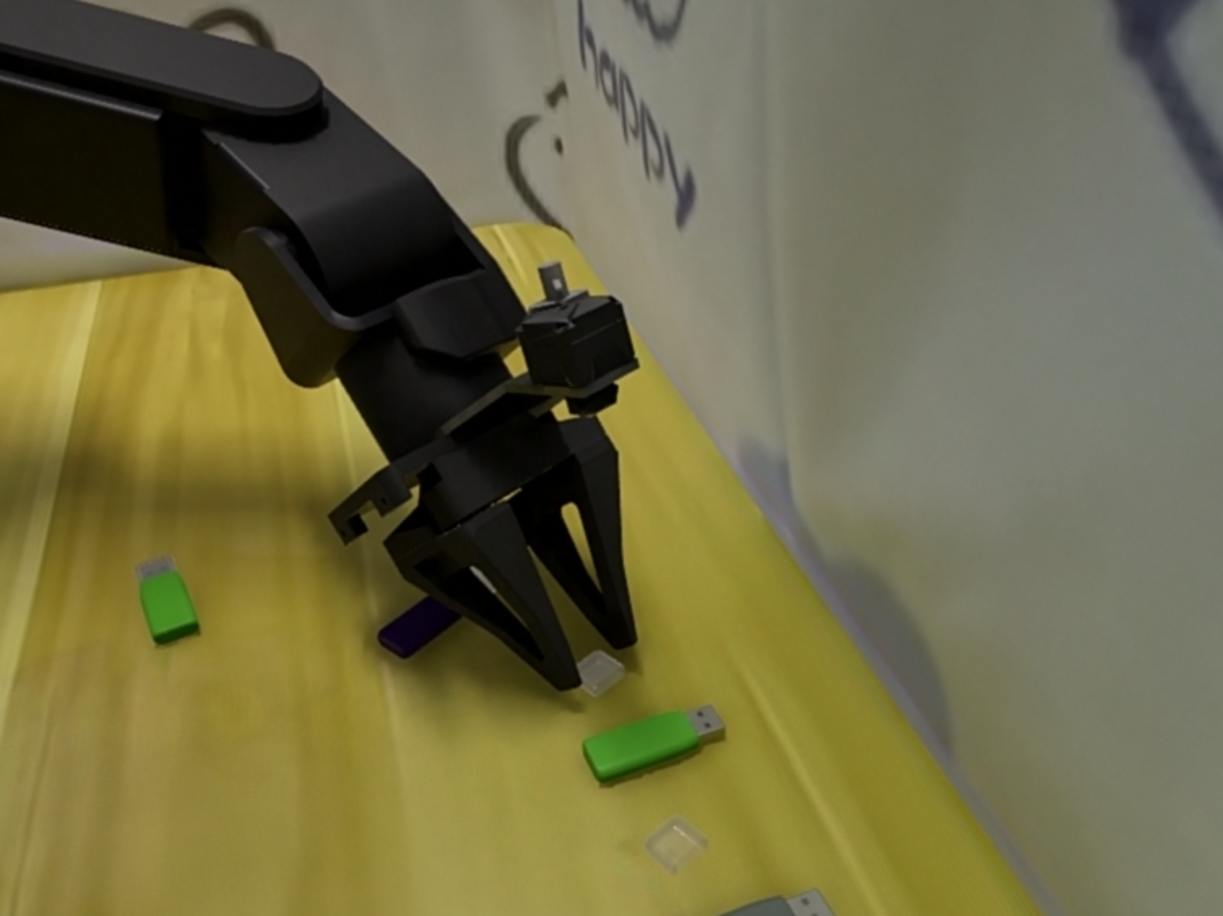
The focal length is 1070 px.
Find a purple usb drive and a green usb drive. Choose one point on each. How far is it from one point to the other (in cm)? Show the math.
Purple usb drive: at (416, 624), depth ≈ 43.2 cm
Green usb drive: at (634, 741), depth ≈ 37.7 cm
Offset across the image ≈ 9.2 cm
Depth offset = 43.2 - 37.7 = 5.5 cm
Total distance = sqrt(offset across the image^2 + depth offset^2) = sqrt(9.2^2 + 5.5^2) = 10.7 cm
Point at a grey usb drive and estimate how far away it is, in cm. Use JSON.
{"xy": [806, 913], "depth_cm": 32.1}
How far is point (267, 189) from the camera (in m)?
0.370
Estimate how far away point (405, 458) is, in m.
0.353
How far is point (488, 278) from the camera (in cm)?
39.5
